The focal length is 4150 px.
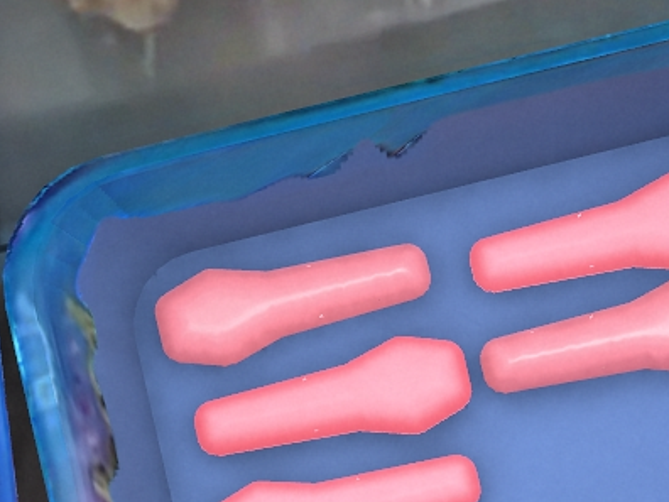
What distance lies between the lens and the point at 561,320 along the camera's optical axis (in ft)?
4.027

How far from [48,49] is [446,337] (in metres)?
0.148

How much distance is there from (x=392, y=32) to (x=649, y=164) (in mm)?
87

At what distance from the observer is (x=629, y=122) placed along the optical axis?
4.008 ft

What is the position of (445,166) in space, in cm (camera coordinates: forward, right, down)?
(121.9, 3.3, -2.5)

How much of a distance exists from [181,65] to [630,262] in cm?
14.7

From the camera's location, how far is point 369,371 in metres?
1.215

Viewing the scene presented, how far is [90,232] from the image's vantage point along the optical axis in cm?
119.1

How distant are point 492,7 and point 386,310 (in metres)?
0.098

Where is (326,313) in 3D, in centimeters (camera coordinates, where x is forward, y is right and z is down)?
(122.1, -0.2, 1.8)

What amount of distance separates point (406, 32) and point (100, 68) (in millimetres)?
92

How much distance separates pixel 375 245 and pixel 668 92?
0.324 feet

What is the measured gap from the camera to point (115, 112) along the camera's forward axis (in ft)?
4.074

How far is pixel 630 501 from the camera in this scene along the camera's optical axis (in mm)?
1219

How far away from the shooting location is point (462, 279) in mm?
1230

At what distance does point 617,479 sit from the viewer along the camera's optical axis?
1220mm

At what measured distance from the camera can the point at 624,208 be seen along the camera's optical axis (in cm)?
122.3

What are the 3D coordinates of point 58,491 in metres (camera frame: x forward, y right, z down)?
(1.161, -0.077, 0.067)
